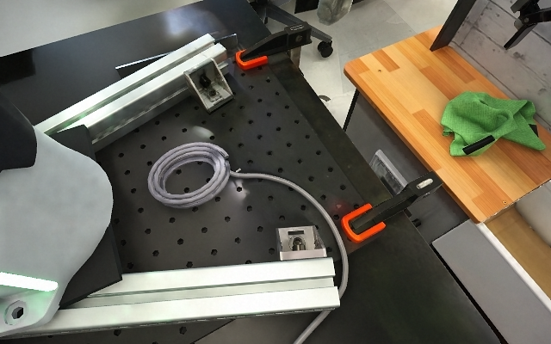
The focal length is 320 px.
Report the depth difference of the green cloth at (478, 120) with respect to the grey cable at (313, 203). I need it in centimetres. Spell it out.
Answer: twenty-three centimetres
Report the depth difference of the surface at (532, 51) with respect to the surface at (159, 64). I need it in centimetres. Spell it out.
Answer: nineteen centimetres
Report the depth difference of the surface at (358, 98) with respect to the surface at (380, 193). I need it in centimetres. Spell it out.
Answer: thirty-three centimetres
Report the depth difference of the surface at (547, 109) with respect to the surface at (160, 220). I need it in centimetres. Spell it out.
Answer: twenty-five centimetres
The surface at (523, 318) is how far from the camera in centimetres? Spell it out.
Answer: fifty-one centimetres
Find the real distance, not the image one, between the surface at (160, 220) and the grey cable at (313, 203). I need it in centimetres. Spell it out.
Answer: sixteen centimetres
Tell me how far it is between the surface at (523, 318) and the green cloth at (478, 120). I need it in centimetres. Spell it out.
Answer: thirty-three centimetres
